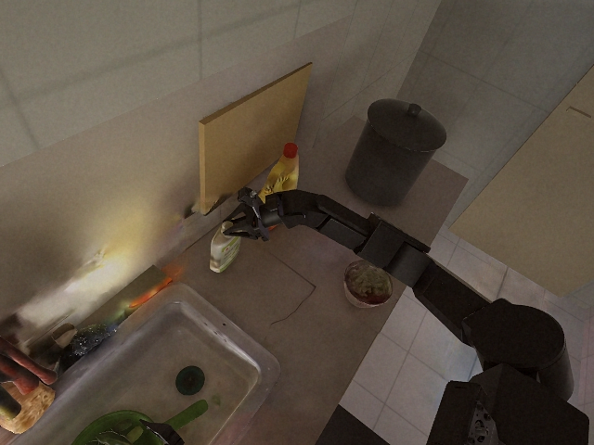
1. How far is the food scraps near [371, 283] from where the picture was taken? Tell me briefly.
Somewhere near 95.7 centimeters.
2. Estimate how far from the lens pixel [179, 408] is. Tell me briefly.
Roughly 84.0 centimeters.
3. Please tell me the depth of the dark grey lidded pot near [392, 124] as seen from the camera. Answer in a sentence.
The depth is 106.1 centimeters.
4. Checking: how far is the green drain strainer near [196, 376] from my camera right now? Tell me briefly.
88.7 centimeters, roughly.
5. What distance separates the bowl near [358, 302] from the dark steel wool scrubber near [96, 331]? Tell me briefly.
Roughly 62.1 centimeters.
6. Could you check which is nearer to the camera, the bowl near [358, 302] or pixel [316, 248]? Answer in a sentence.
The closer one is the bowl near [358, 302].
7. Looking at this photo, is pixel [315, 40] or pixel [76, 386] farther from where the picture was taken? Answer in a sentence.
It would be pixel [315, 40].
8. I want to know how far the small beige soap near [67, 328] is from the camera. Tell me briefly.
Around 70.8 centimeters.
